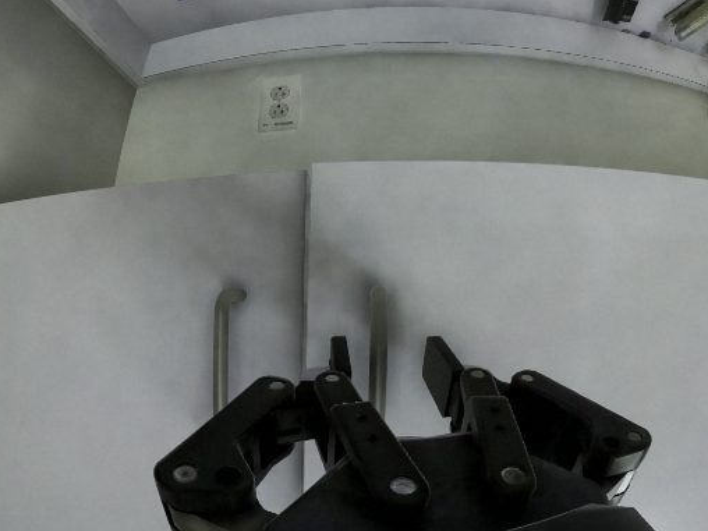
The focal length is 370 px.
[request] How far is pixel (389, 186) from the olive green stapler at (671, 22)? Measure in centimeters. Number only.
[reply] 85.9
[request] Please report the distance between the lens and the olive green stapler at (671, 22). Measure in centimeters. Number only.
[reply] 45.0
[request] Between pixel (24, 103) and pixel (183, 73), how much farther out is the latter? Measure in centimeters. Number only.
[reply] 26.2
